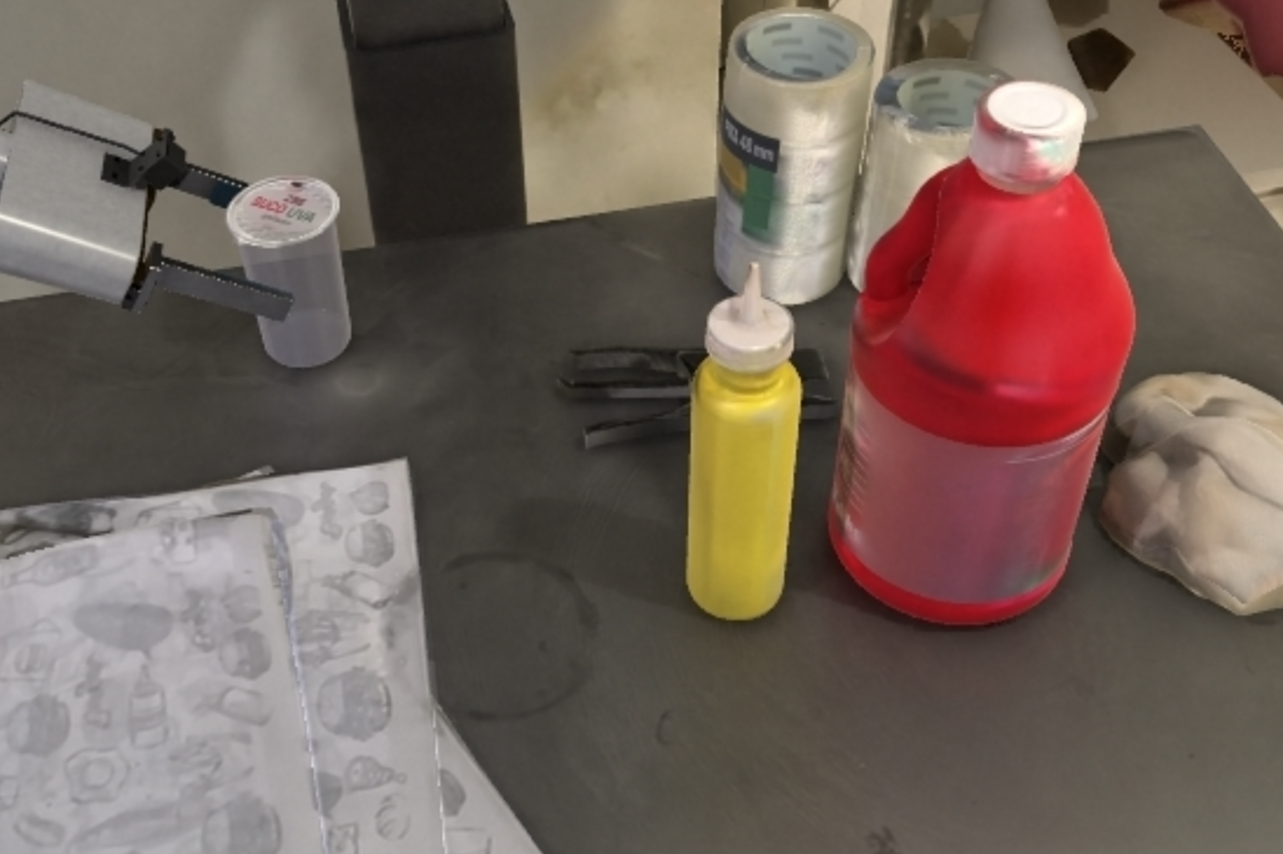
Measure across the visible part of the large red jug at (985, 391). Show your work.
True size ~ 12.6 cm
Endpoints: (850, 356), (1104, 423)
Size in pixels = sqrt((1104 - 850)**2 + (423 - 356)**2) = 263 px
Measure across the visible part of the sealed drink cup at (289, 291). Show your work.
True size ~ 13.1 cm
Endpoints: (278, 175), (296, 366)
Size in pixels = sqrt((296 - 278)**2 + (366 - 175)**2) = 192 px
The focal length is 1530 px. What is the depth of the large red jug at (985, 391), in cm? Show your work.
Depth = focal length * true size / size in pixels = 1530 * 12.6 / 263 = 73.3 cm
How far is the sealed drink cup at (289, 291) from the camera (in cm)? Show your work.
Depth = focal length * true size / size in pixels = 1530 * 13.1 / 192 = 104.4 cm
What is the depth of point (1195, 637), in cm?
83.0
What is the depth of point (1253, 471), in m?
0.831
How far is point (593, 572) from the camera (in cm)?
89.9
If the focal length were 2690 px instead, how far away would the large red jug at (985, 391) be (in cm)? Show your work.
Depth = focal length * true size / size in pixels = 2690 * 12.6 / 263 = 128.9 cm
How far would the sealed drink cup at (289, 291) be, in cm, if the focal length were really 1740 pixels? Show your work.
Depth = focal length * true size / size in pixels = 1740 * 13.1 / 192 = 118.7 cm
